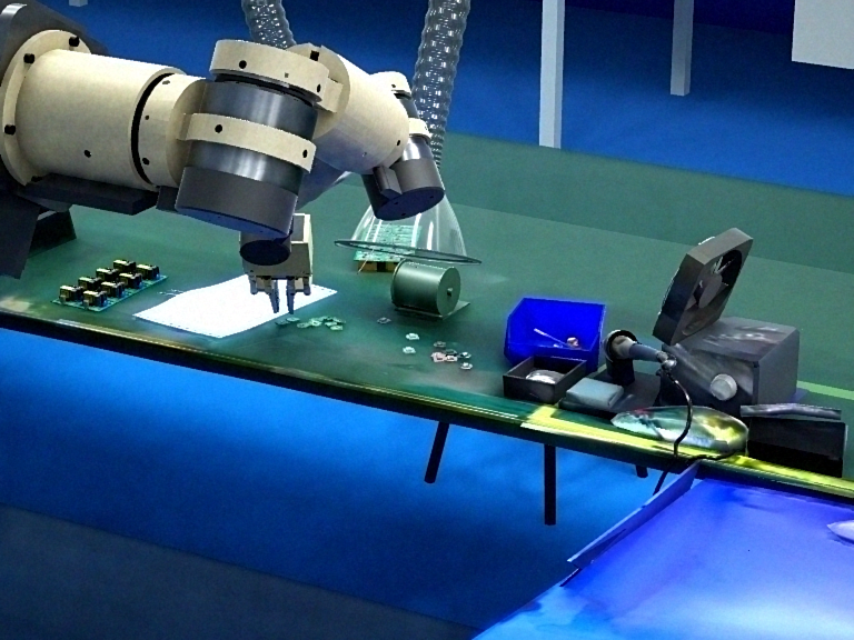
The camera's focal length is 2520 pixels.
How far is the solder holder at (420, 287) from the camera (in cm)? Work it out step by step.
Physical size: about 8.8 cm
Edge pixels: (391, 283), (459, 295)
Apparent size = sqrt((459 - 391)^2 + (295 - 283)^2) = 69 px
Depth = focal length * physical size / apparent size = 2520 * 8.8 / 69 = 321.4 cm
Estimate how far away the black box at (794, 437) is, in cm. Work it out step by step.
Physical size: about 11.0 cm
Edge pixels: (748, 432), (846, 444)
Apparent size = sqrt((846 - 748)^2 + (444 - 432)^2) = 99 px
Depth = focal length * physical size / apparent size = 2520 * 11.0 / 99 = 280.0 cm
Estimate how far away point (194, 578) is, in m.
4.083
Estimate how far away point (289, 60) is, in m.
2.296
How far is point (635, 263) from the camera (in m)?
3.374
